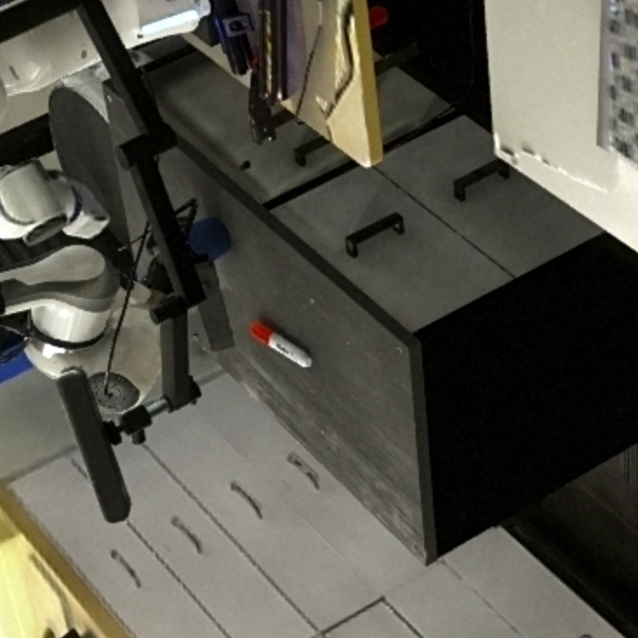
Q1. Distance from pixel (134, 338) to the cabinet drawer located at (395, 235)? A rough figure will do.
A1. 0.4 meters.

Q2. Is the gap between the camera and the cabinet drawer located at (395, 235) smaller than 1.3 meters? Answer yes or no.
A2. No.

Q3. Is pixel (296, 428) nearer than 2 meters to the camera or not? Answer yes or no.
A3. No.

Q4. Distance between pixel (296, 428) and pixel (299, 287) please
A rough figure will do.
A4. 0.3 meters.

